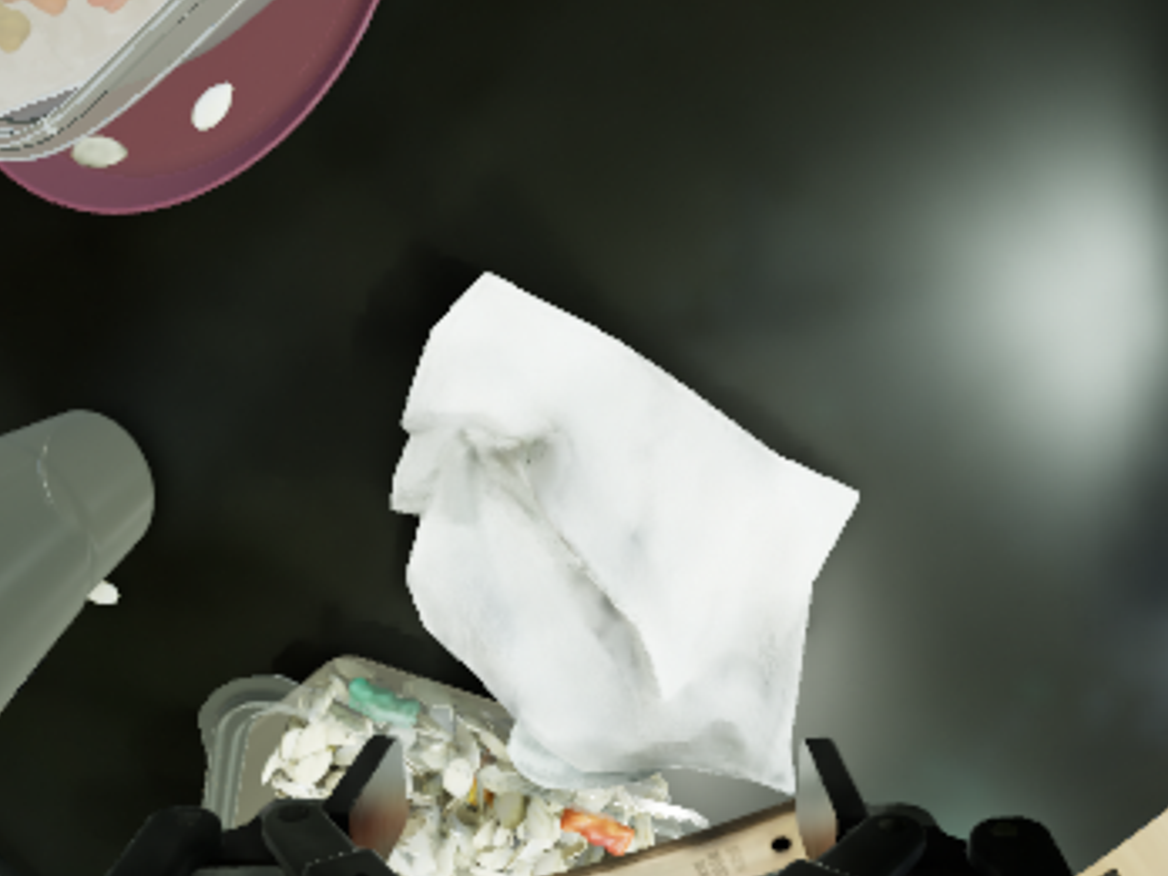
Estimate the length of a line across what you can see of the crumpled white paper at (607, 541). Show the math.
Actual span ≈ 14.6 cm
Endpoints: (392, 494), (811, 586)
Apparent span = √((811 − 392)² + (586 − 494)²) = 429 px
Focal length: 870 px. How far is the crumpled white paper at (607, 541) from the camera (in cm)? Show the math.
Depth = focal length × actual span / apparent span = 870 × 14.6 / 429 = 29.6 cm
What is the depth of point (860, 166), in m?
0.261
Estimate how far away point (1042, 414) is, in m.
0.287
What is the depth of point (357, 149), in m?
0.259
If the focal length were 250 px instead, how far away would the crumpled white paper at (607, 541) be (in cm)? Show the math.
Depth = focal length × actual span / apparent span = 250 × 14.6 / 429 = 8.5 cm
